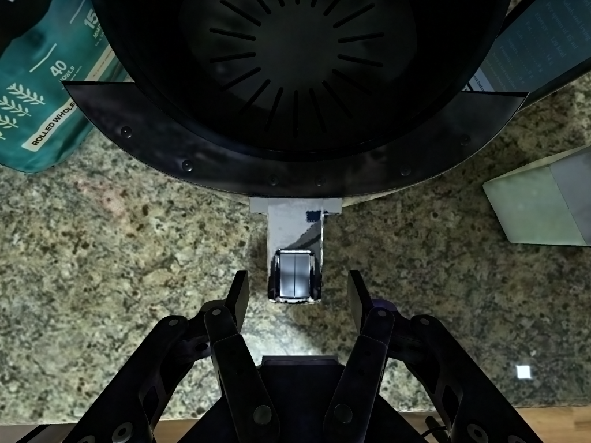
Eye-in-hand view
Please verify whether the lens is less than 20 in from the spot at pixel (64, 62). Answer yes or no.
yes

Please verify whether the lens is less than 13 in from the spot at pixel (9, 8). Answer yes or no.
yes

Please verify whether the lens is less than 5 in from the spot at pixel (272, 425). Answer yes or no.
yes

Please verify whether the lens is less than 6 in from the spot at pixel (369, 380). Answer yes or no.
yes

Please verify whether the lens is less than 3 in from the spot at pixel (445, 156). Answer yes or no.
no

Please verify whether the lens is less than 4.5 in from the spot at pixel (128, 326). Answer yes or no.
no

